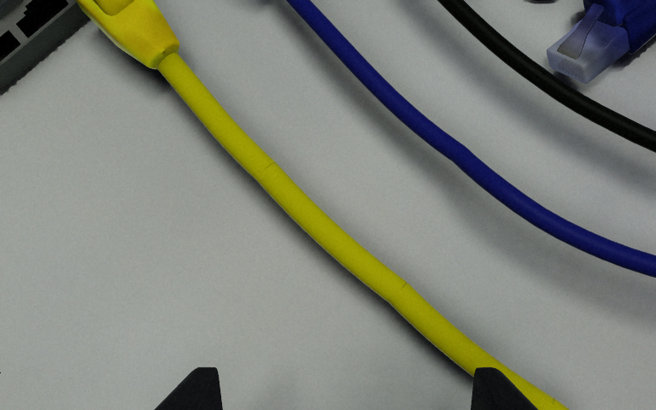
Distance and direction, both horizontal and vertical, from the gripper's aim to point (528, 90)? Use cm. Answer: 4.3 cm right and 0.9 cm up should do it.
How far should you strafe to line up with the yellow network cable located at (172, 67)? Use cm. Answer: Maybe 3.8 cm left.
From the gripper's perspective, how far above or below its aim is the yellow network cable located at (172, 67)? Use cm. Answer: Should be 1.8 cm up.
What lateral offset do the fingertips have to make up to be aligned with the black network cable located at (608, 120)? Use cm. Answer: Just about 5.4 cm right.
